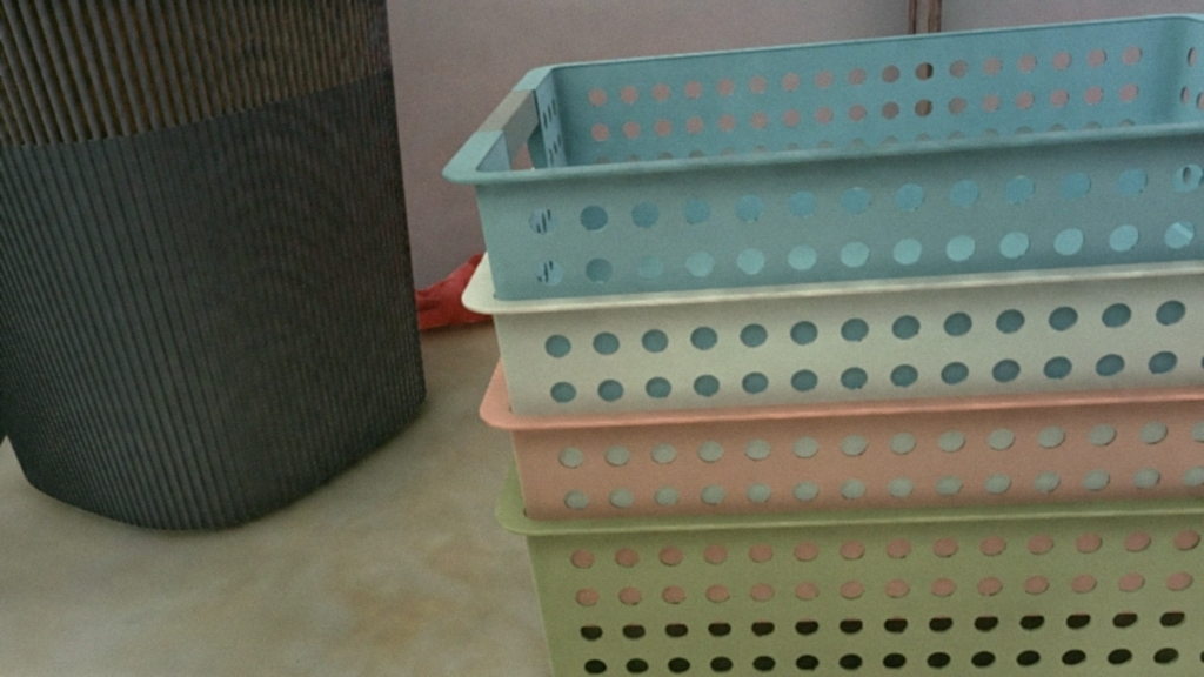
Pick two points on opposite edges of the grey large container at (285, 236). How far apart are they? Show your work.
Physical size ≈ 24.1 cm
Edges: (213, 17), (213, 527)
Size in pixels = 527 - 17 = 510 px
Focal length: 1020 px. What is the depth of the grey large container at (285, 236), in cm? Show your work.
Depth = focal length · physical size / size in pixels = 1020 · 24.1 / 510 = 48.2 cm
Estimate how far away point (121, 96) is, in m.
0.417
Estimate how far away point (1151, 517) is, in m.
0.317
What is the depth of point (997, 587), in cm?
33.4
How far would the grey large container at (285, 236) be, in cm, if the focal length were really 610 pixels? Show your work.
Depth = focal length · physical size / size in pixels = 610 · 24.1 / 510 = 28.8 cm
